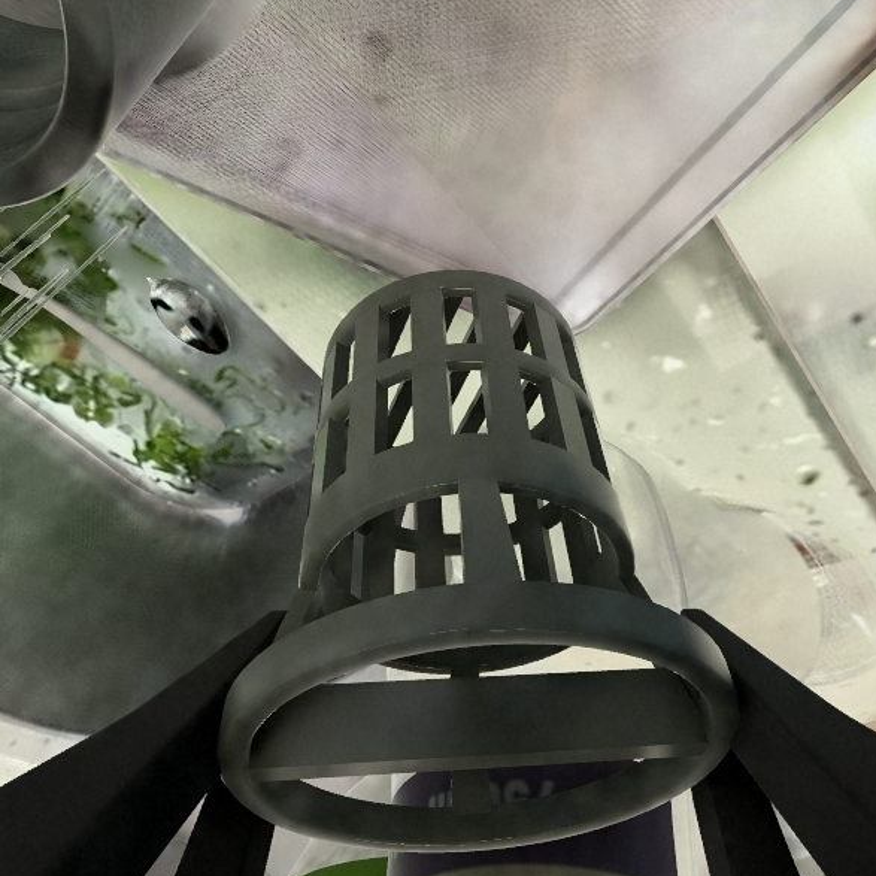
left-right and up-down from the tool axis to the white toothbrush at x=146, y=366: left by 7.5 in, down by 3.1 in
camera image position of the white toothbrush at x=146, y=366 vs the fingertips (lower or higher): higher
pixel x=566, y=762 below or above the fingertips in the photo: below
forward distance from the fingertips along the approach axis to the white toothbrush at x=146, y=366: 12.0 in
